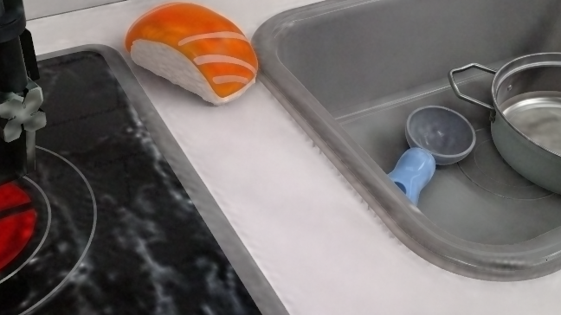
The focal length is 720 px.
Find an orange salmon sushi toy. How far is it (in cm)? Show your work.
Location: (172, 42)
Edge pixels: (138, 18), (255, 79)
Span in pixels = √((255 − 138)² + (79 − 18)²) = 132 px
Actual span ≈ 5.7 cm
Depth = focal length × actual span / span in pixels = 720 × 5.7 / 132 = 31.1 cm
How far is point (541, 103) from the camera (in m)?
0.42
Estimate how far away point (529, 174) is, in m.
0.36
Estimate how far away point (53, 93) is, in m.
0.30
